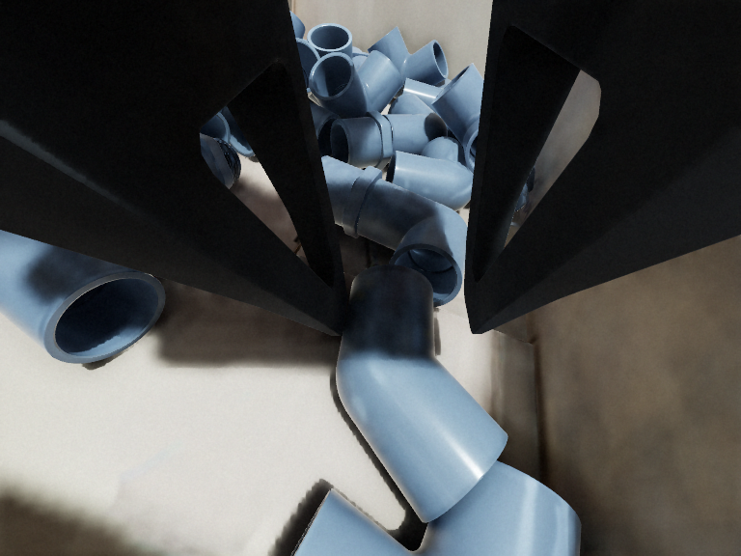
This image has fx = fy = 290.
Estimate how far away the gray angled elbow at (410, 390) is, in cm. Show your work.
Physical size ≈ 5.5 cm
Endpoints: (354, 279), (464, 496)
Apparent size = √((464 - 354)² + (496 - 279)²) = 243 px
Depth = focal length × physical size / apparent size = 290 × 5.5 / 243 = 6.6 cm
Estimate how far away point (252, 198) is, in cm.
13.9
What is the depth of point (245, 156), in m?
0.159
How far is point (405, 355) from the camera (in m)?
0.067
